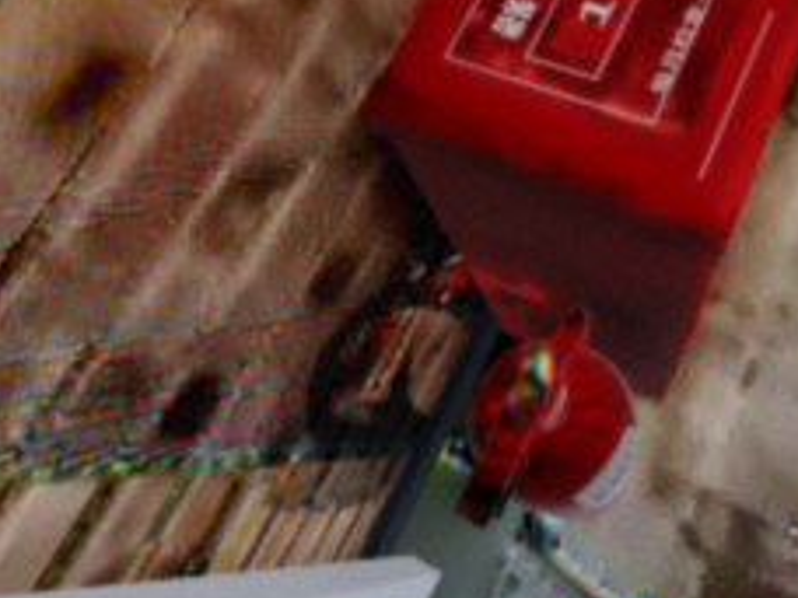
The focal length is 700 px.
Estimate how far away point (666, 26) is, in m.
0.371
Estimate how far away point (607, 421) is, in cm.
46.9
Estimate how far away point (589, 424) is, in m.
0.459
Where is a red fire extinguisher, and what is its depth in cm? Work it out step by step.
Pixel: (540, 452)
Endpoints: (469, 417), (637, 417)
Apparent size = 637 - 469 = 168 px
True size ≈ 11.6 cm
Depth = focal length · true size / apparent size = 700 · 11.6 / 168 = 48.3 cm
